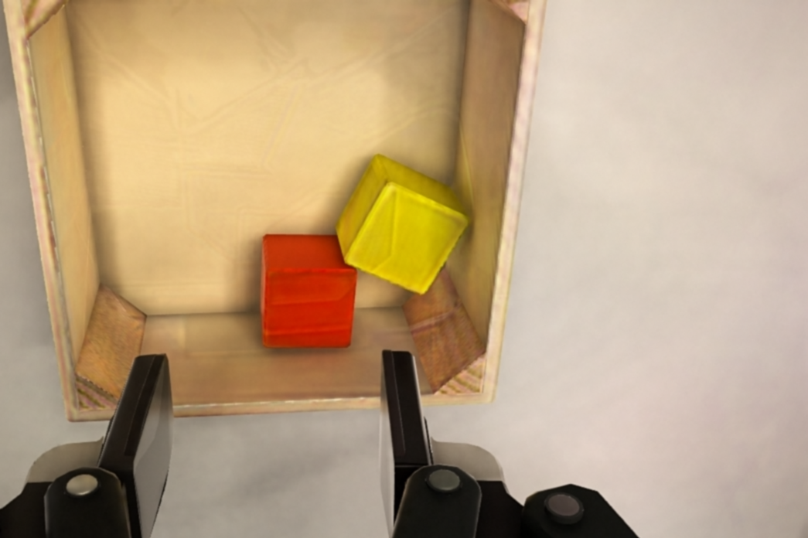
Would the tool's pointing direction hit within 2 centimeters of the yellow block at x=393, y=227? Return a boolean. false
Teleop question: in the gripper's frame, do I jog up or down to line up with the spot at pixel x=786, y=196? down
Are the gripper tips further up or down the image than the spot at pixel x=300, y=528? up
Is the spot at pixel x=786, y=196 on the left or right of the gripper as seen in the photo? right
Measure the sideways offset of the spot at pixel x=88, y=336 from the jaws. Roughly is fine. 6 centimeters left
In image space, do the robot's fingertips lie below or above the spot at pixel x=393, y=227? below
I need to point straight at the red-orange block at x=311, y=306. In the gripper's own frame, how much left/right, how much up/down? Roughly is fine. 1 centimeter right; 4 centimeters down
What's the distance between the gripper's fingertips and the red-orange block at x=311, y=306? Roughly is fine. 10 centimeters
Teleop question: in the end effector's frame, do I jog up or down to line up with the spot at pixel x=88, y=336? down
